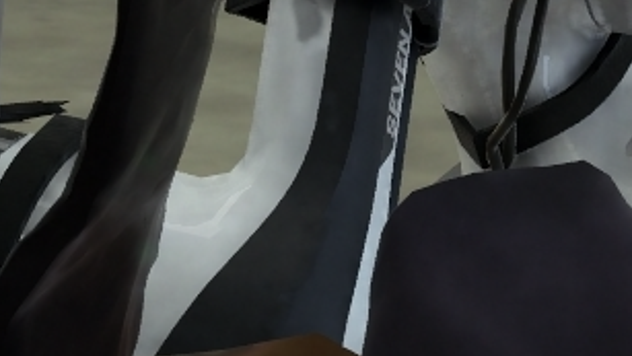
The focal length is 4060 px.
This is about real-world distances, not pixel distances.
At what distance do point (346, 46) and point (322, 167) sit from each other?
3.5cm

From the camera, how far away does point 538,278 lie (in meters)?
0.634

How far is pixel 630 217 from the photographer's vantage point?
652 mm

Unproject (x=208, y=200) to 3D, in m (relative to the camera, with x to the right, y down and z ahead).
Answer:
(-0.029, 0.006, 1.086)

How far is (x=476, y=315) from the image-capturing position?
621 mm

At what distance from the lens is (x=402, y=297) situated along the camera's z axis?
24.56 inches

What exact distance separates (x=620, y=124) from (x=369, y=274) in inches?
17.93

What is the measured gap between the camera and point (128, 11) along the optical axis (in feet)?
1.989

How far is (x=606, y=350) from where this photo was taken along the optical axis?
0.626m

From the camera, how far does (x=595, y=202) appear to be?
2.138 ft

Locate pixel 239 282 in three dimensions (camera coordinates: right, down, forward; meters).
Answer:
(-0.020, 0.028, 1.066)

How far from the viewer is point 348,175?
1.086 m

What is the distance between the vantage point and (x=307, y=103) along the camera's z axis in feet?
3.584

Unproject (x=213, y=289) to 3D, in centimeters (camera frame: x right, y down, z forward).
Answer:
(-2.7, 2.9, 106.6)

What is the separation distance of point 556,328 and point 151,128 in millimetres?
70
